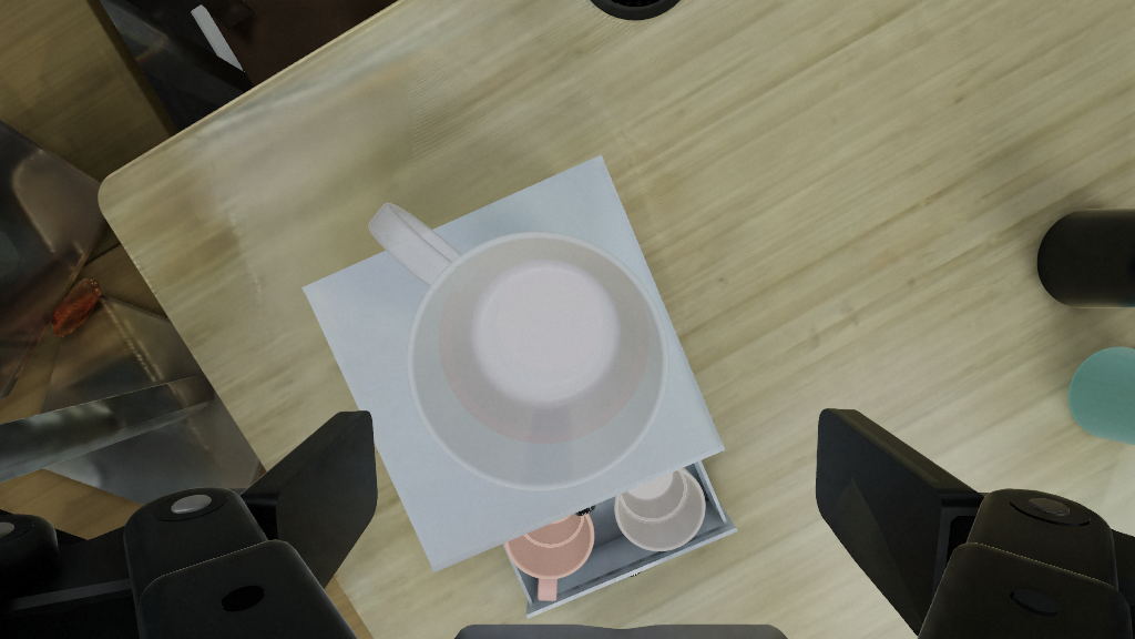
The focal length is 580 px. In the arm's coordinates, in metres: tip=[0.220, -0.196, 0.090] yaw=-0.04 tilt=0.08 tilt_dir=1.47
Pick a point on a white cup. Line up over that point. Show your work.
White cup: at (565, 327)
Spot straight below the gripper: (578, 358)
Gap right in the image ≈ -0.005 m
Gap up in the image ≈ 0.013 m
Image right, in the arm's axes = (cos(yaw), sin(yaw)) = (cos(-0.04), sin(-0.04)) = (0.999, -0.040)
Image up, in the arm's axes = (-sin(yaw), cos(yaw)) = (0.040, 0.999)
Move = gap right · image right + gap up · image up = -0.005 · (0.999, -0.040) + 0.013 · (0.040, 0.999) = (-0.004, 0.013) m
Goal = tip + move = (0.220, -0.196) + (-0.004, 0.013) = (0.216, -0.183) m
Length of the move = √((-0.004)² + 0.013²) = 0.014 m
Already lined up (within 0.02 m)? 0.014 < 0.02, so yes
